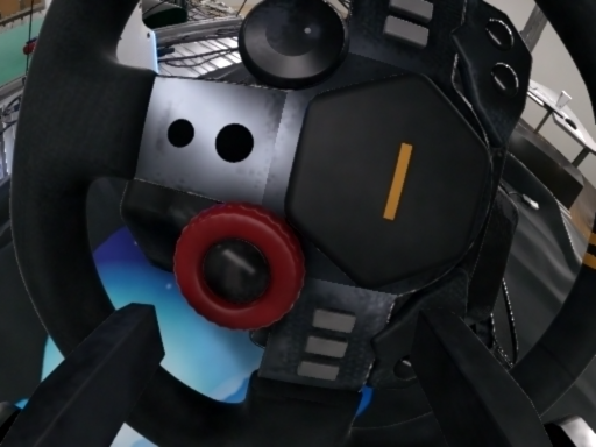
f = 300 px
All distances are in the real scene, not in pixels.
the point at <72, 219> / the point at <114, 211> distance: 171 millimetres
estimated depth of the point at <437, 61>: 80 millimetres
estimated 3D distance, the point at <330, 75> to the point at <295, 255>: 53 millimetres
larger camera distance the point at <114, 211> or the point at <72, 219>: The point at <114, 211>
the point at <449, 29> z-depth: 77 millimetres
